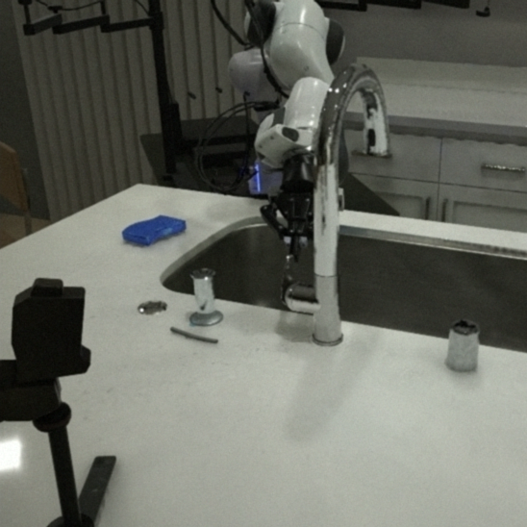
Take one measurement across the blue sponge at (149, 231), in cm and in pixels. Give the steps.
True span ≈ 12.5 cm
Opposite edges: (125, 240), (184, 220)
Span in the image = √((184 − 125)² + (240 − 220)²) = 62 px
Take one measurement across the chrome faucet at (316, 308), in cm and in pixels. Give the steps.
True span ≈ 7.2 cm
Opposite edges: (294, 310), (341, 307)
Span in the image = √((341 − 294)² + (310 − 307)²) = 47 px
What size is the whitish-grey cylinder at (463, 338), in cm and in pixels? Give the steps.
True span ≈ 7.3 cm
Opposite edges: (461, 372), (465, 320)
Span in the image = √((465 − 461)² + (372 − 320)²) = 52 px
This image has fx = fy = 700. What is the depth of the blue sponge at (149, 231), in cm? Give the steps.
Depth = focal length × true span / span in the image = 700 × 12.5 / 62 = 141.1 cm
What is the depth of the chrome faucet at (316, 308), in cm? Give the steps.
Depth = focal length × true span / span in the image = 700 × 7.2 / 47 = 107.2 cm
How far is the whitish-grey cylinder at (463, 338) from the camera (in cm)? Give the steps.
Depth = focal length × true span / span in the image = 700 × 7.3 / 52 = 98.3 cm
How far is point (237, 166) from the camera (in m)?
2.299
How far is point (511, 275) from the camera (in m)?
1.443
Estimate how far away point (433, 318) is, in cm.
153.0
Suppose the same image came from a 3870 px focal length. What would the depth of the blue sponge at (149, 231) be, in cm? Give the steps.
Depth = focal length × true span / span in the image = 3870 × 12.5 / 62 = 780.2 cm
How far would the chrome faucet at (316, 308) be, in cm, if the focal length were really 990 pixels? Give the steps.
Depth = focal length × true span / span in the image = 990 × 7.2 / 47 = 151.7 cm
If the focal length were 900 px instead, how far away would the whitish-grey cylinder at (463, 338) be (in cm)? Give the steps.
Depth = focal length × true span / span in the image = 900 × 7.3 / 52 = 126.3 cm
